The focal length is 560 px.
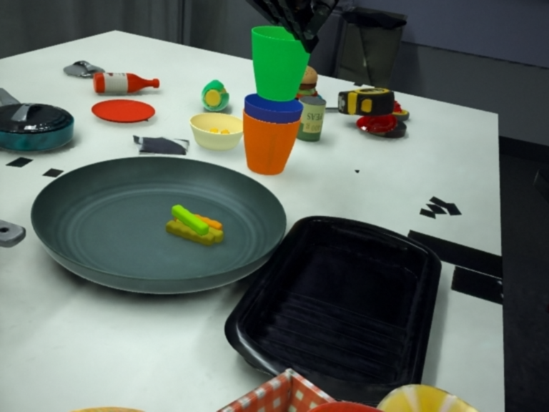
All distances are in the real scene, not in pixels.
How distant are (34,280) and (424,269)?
362mm

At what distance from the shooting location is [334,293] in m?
0.538

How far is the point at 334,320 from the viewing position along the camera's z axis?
0.500 metres

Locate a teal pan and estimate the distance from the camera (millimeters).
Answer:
(21, 145), 714 millimeters

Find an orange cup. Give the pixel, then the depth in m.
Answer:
(264, 137), 0.721 m

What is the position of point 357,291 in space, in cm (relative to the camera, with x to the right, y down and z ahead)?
(8.1, 8.3, 54.7)

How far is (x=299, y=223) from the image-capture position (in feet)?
1.934

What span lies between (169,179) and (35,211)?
0.175 m

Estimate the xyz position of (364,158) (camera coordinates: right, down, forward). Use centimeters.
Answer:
(13.6, -7.2, 85.7)

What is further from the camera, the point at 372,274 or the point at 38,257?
the point at 372,274

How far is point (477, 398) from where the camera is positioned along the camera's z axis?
446 millimetres

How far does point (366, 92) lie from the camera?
93.8cm

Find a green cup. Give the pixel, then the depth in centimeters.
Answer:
(270, 54), 67.3 centimeters

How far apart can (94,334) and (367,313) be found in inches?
9.41

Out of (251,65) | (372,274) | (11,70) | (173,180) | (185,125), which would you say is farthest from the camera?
(251,65)

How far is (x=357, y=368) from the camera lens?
0.454 m

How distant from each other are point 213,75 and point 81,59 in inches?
10.35

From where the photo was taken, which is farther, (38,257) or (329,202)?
(329,202)

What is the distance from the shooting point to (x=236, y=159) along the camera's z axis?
792 millimetres

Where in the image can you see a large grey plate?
[109,203]

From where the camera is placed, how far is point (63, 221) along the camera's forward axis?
573mm
